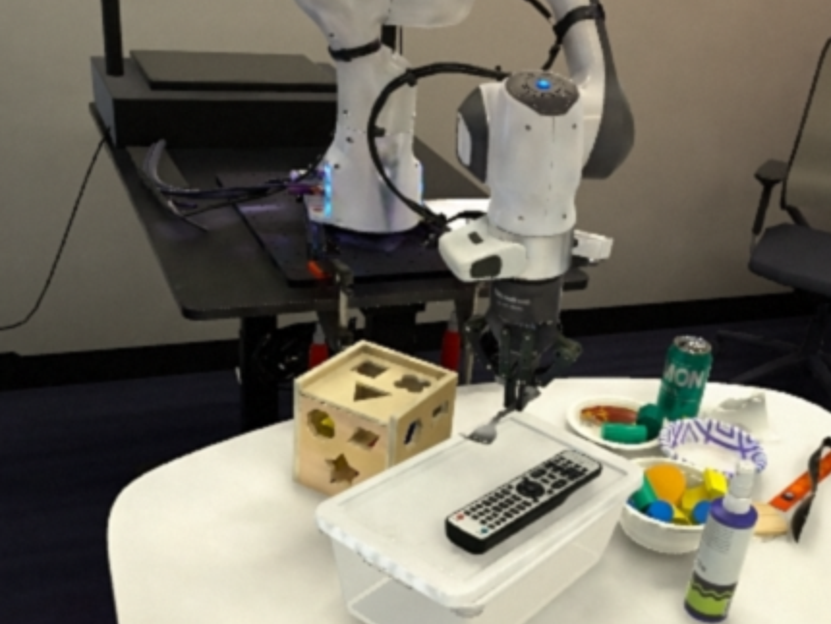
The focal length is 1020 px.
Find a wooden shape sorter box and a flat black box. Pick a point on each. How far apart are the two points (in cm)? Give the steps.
Wooden shape sorter box: at (343, 391), depth ≈ 119.7 cm
Flat black box: at (209, 68), depth ≈ 194.6 cm
Offset across the image ≈ 75.7 cm
Depth offset = 194.6 - 119.7 = 74.9 cm
Total distance = √(offset across the image² + depth offset²) = √(75.7² + 74.9²) = 106.5 cm
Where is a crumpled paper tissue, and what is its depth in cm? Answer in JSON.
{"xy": [746, 416], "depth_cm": 155.7}
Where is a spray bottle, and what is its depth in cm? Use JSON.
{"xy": [731, 518], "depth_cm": 106.4}
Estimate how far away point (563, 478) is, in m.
1.068
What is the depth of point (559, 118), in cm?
91.3
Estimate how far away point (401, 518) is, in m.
1.014
